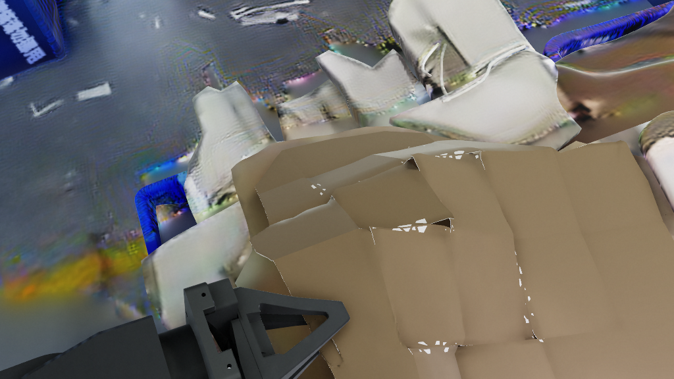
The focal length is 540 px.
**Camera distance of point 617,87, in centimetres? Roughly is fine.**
About 83 cm.

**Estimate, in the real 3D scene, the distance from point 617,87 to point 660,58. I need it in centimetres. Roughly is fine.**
About 16 cm.

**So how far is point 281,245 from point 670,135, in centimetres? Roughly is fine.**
About 40 cm.

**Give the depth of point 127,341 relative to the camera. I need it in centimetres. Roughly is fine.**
About 30 cm.

